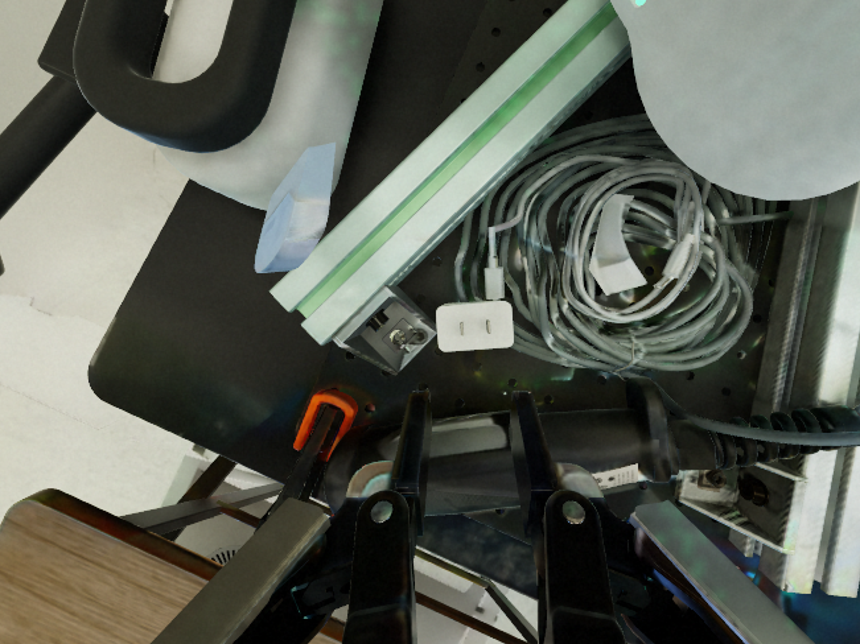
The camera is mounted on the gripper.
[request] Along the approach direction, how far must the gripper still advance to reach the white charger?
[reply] 55mm along the approach axis.
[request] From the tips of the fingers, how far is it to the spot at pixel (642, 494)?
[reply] Estimated at 169mm.
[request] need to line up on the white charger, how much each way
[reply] Move the gripper 15mm right and 4mm up.
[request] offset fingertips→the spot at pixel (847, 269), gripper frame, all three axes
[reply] Shift 198mm right, 24mm up and 73mm forward.
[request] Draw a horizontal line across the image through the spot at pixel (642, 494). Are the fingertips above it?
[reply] Yes.
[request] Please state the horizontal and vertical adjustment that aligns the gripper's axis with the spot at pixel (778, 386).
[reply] It's 183mm right and 46mm down in the gripper's frame.
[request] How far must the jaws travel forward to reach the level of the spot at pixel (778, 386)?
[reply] About 64mm, forward only.
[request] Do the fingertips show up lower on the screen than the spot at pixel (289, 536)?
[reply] No.
